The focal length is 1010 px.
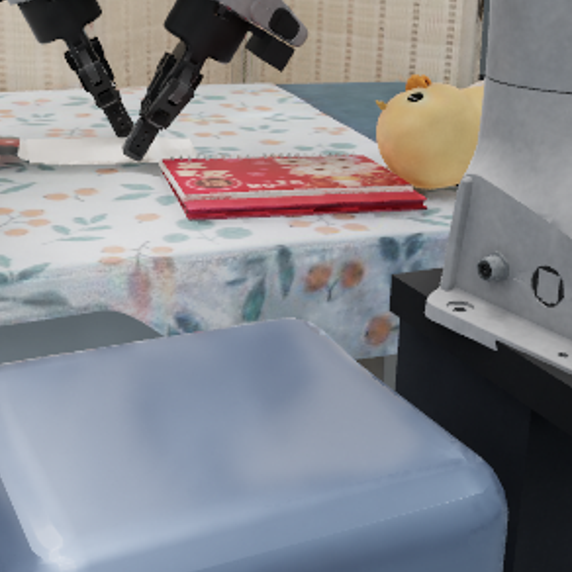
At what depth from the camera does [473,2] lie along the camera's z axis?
1.473 m

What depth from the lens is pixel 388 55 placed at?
5.259 feet

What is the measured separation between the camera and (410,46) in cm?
157.0

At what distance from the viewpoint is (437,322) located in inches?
23.84

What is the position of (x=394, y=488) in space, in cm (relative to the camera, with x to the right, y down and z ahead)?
(4.4, 8.2, 41.7)

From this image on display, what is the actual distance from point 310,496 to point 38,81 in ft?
3.658

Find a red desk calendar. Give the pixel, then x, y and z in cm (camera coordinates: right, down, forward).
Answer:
[355,175], at (6.5, -10.3, 93.5)

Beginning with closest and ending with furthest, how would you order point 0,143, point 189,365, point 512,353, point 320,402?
point 320,402 → point 189,365 → point 512,353 → point 0,143

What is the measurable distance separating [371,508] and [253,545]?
5.2 cm

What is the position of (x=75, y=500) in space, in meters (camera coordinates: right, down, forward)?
(-0.081, 0.082, 0.394)

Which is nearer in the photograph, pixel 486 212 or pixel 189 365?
pixel 189 365

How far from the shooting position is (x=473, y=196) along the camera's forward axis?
598 mm

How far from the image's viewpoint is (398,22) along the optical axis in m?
1.575

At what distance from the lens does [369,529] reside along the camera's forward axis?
1.327ft

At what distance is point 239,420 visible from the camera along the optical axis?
0.459 metres

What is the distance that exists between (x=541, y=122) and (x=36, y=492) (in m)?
0.338

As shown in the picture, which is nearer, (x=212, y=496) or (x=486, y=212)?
(x=212, y=496)

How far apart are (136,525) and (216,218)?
18.73 inches
